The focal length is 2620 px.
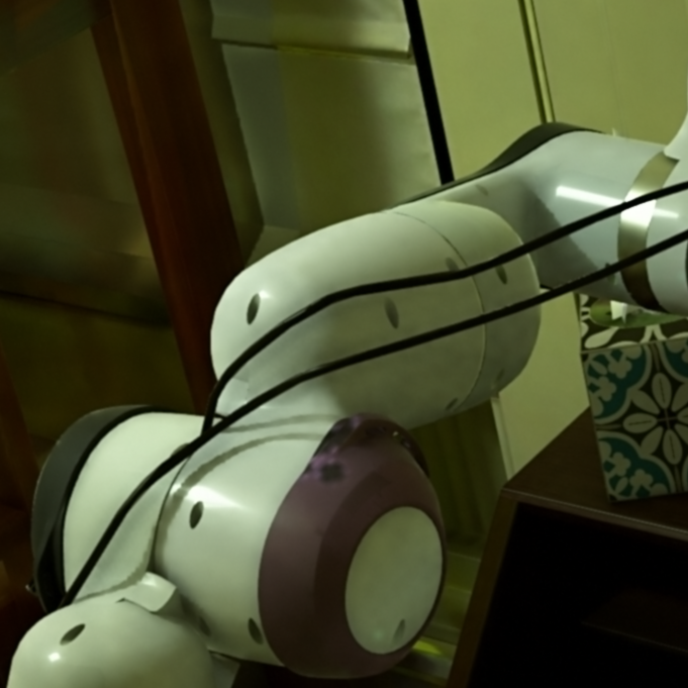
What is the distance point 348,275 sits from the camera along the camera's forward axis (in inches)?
49.09

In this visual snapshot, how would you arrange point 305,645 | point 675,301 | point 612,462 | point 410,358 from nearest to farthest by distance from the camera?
point 305,645, point 410,358, point 675,301, point 612,462

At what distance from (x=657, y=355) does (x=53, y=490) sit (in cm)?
69.6

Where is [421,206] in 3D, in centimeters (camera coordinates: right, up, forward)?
(3.9, 7.0, 133.1)

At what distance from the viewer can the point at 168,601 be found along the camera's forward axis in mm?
1200

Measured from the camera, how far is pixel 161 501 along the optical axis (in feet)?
3.989

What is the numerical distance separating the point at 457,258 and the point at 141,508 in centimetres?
20.2

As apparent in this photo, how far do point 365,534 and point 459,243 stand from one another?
19.1 cm

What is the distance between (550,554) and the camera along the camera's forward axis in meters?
2.004

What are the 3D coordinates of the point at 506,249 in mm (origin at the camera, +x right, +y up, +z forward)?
(82, 48, 1316)

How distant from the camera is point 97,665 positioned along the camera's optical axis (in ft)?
3.818

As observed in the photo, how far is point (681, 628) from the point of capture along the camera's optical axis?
197.0 cm

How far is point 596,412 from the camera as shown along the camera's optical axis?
188.1 centimetres

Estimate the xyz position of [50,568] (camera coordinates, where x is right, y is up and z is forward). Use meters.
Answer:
(-0.141, -0.107, 1.255)

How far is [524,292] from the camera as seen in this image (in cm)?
131.5

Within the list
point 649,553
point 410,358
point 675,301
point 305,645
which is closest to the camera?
point 305,645

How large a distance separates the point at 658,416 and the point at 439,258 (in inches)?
24.85

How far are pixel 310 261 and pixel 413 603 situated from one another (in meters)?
0.176

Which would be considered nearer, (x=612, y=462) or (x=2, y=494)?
(x=612, y=462)

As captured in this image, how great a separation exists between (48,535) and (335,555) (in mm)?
164

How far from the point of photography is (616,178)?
1.499 meters

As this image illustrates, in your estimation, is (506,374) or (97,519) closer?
(97,519)

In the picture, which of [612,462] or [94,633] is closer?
[94,633]
